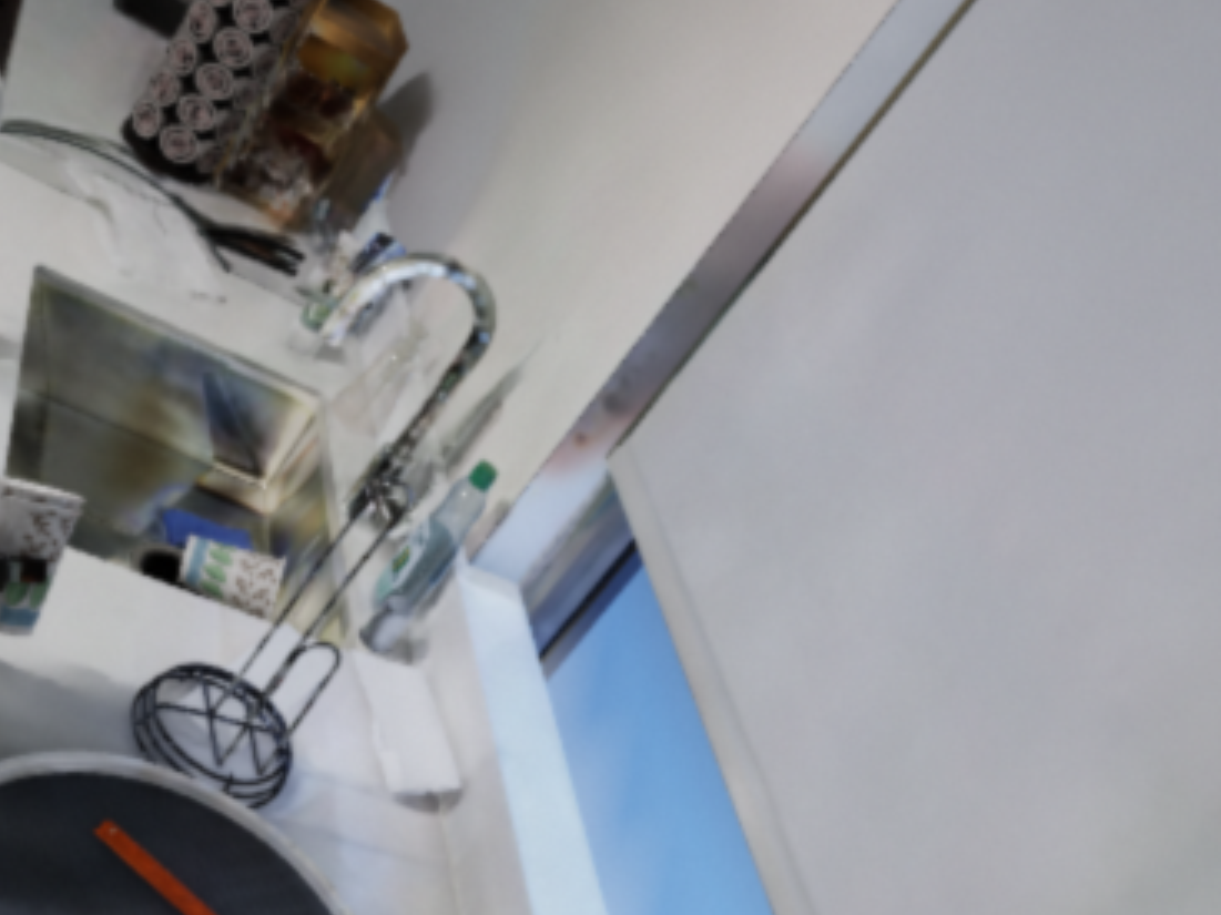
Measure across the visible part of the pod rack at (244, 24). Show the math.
Physical size ~ 15.0 cm
Opposite edges: (180, 23), (270, 73)
Size in the image = sqrt((270 - 180)**2 + (73 - 23)**2) = 103 px
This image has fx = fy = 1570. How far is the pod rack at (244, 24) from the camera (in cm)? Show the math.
Distance = focal length * physical size / size in the image = 1570 * 15.0 / 103 = 228.6 cm
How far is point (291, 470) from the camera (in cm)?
223.8
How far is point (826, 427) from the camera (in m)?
1.47
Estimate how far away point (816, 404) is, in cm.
149.8
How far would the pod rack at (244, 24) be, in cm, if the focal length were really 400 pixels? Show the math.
Distance = focal length * physical size / size in the image = 400 * 15.0 / 103 = 58.3 cm
